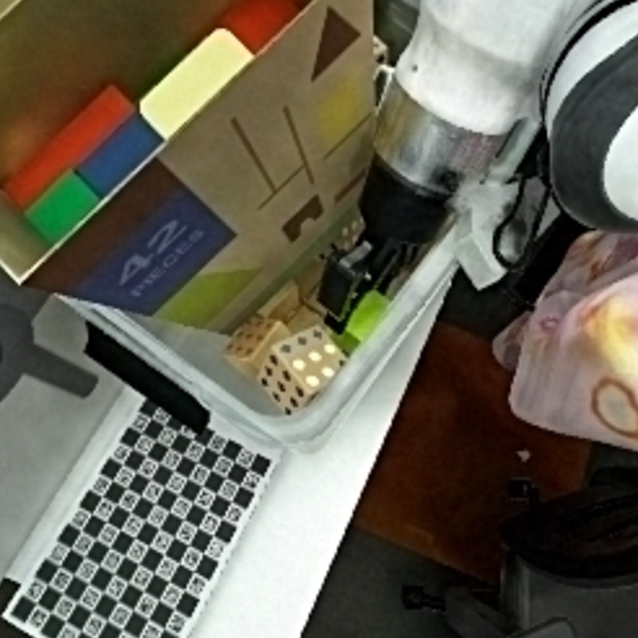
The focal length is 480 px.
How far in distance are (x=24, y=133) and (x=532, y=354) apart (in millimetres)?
326

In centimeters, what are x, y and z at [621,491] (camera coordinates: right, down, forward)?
(45.2, 26.2, 62.6)

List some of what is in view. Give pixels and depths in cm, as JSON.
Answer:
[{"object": "long red block", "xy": [105, 107], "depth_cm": 31.0}, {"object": "checkerboard calibration board", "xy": [162, 488], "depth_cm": 56.0}]

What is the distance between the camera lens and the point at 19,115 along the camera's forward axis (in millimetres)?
292

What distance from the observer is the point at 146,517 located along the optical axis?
0.548m

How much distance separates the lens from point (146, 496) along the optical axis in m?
0.558

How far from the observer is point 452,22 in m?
0.268

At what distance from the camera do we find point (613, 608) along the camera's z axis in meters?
0.564

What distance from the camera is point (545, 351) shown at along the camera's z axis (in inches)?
10.47

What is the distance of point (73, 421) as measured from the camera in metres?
0.557

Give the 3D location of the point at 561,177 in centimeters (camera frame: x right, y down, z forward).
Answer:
(13.0, -7.0, 24.0)

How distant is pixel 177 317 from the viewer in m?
0.387
